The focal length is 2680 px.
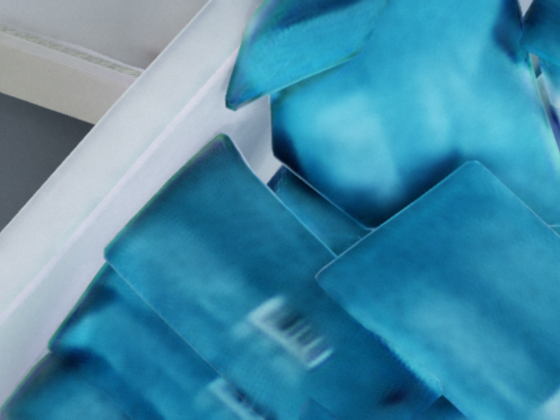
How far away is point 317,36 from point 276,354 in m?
0.10

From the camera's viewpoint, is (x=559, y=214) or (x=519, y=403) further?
(x=559, y=214)

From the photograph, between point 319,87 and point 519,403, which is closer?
point 519,403

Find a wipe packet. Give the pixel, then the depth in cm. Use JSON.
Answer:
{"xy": [235, 281], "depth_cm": 81.9}

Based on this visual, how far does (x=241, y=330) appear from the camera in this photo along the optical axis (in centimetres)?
80.8

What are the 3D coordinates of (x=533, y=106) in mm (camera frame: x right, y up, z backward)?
(80, 33, -848)

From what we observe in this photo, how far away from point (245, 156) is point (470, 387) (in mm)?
159

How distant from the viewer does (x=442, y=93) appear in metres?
0.84

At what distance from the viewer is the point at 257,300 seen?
2.671ft

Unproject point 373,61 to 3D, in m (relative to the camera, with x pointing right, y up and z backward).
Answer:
(0.030, 0.047, -0.845)

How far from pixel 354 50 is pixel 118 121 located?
0.08m

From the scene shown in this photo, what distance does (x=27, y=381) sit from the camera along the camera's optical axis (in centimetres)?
84.4

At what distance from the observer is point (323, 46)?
2.741ft

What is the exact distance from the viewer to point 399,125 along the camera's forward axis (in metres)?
0.85

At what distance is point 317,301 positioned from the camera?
81.0 cm

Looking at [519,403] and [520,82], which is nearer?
[519,403]

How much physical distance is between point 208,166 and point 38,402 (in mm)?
91

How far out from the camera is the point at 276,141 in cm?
85.0
